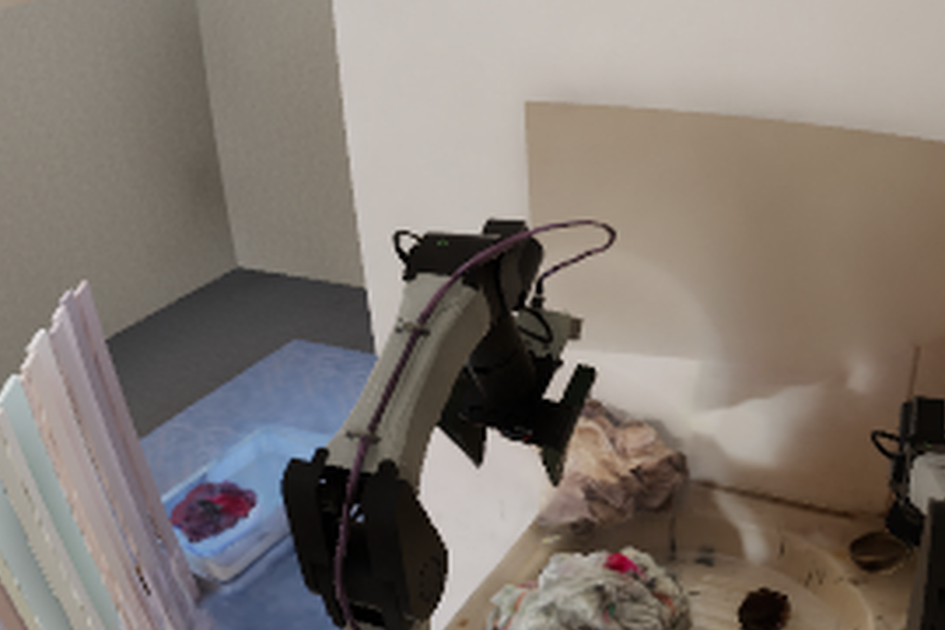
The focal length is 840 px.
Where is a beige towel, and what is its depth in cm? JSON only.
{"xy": [596, 484], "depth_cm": 121.0}
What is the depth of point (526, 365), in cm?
77.2
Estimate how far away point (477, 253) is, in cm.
65.2
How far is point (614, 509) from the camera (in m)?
1.202
